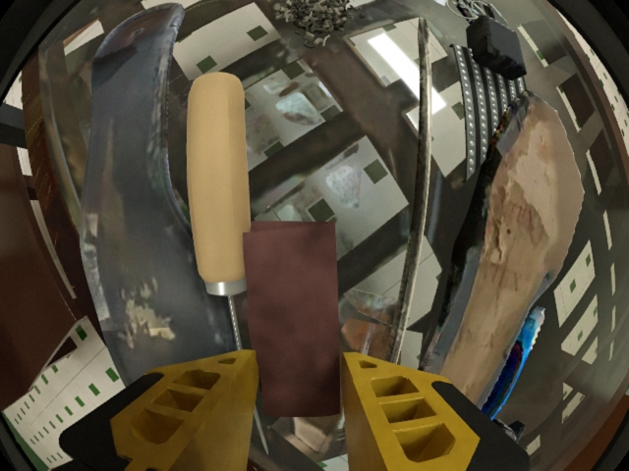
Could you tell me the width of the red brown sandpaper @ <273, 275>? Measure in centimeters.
3.2 centimeters
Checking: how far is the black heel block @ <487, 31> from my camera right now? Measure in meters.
0.084 meters
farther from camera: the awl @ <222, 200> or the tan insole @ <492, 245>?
The tan insole
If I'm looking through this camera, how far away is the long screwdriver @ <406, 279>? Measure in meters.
0.103 meters
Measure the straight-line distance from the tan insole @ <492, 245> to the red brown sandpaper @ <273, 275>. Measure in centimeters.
9.9 centimeters
